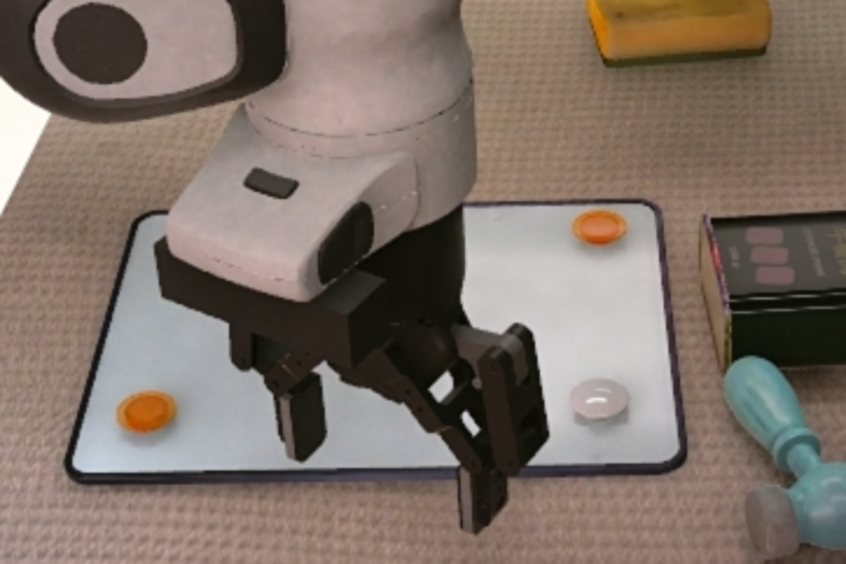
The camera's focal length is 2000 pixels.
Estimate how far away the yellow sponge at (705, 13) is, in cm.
124.4
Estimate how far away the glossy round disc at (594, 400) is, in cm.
96.6
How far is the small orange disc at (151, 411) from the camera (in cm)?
98.4
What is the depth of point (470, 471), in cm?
82.6
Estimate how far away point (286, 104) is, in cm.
73.1
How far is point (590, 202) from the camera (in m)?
1.13
